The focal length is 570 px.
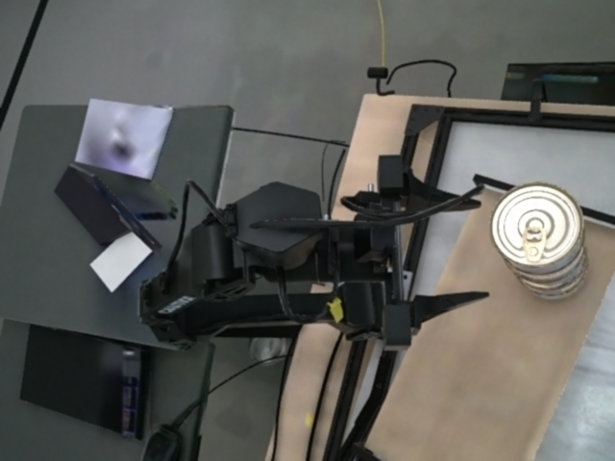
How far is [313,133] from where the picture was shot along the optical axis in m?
2.103

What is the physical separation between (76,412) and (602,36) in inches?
68.95

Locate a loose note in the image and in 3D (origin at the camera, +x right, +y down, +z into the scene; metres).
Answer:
(121, 253), at (-0.350, 0.042, 1.078)

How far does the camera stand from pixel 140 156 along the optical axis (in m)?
1.122

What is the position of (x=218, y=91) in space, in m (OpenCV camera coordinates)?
(-0.367, -0.573, 2.367)

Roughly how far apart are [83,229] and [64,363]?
0.279m

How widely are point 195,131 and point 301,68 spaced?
1228 millimetres

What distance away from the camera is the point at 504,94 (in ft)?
4.038

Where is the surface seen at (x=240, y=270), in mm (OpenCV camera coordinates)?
(-59, 35, 508)

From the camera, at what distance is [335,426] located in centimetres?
94.0

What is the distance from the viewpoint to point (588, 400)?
0.806m

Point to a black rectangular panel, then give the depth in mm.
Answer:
(68,374), 1154 mm

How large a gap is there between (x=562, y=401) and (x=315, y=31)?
1.769m

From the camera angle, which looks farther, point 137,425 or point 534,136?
point 137,425

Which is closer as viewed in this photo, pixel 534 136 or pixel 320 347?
pixel 534 136

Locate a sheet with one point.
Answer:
[135, 148]

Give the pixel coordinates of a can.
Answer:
(540, 244)

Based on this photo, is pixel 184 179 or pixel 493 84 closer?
pixel 184 179

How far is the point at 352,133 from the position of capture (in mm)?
2032

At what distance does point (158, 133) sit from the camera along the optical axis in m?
1.117

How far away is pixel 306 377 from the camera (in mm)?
1001
